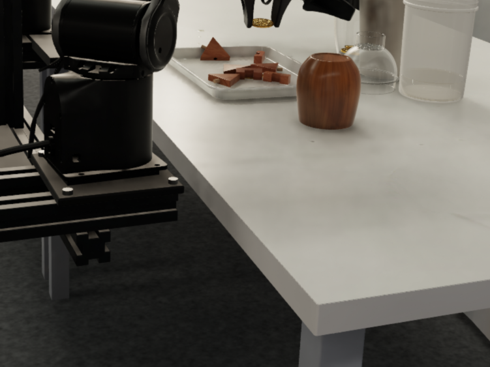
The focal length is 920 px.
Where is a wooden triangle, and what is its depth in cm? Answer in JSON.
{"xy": [213, 52], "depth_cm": 135.1}
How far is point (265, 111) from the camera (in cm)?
112.9
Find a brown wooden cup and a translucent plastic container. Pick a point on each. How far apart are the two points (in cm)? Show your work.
Brown wooden cup: at (321, 96), depth ~ 105.4 cm
Translucent plastic container: at (438, 81), depth ~ 121.2 cm
Gap across the image ~ 15.3 cm
Depth gap = 121.2 - 105.4 = 15.8 cm
Straight-line distance = sqrt(gap across the image**2 + depth gap**2) = sqrt(15.3**2 + 15.8**2) = 22.0 cm
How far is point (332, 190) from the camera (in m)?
0.883
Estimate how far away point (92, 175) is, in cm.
80.6
